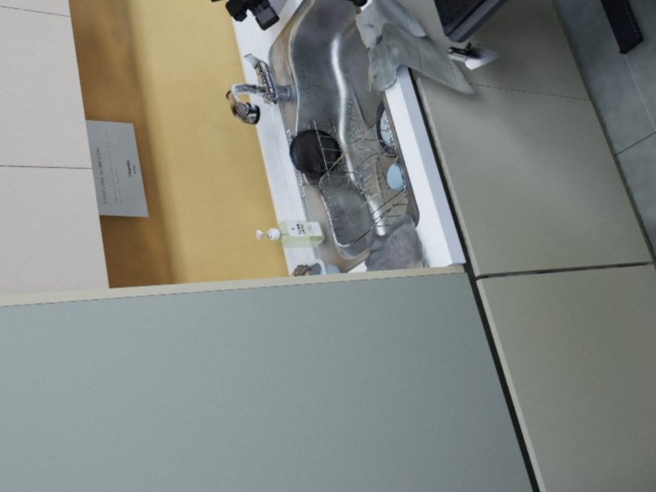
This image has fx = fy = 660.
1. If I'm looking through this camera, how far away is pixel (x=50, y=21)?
1.58 m
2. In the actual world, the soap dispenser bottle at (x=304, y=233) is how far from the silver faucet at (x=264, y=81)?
0.52 m
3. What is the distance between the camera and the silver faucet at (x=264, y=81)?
2.08 m
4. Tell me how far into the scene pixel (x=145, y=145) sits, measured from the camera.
1.94 m
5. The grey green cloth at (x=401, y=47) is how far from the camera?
1.67 m
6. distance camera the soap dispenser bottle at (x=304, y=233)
1.92 m
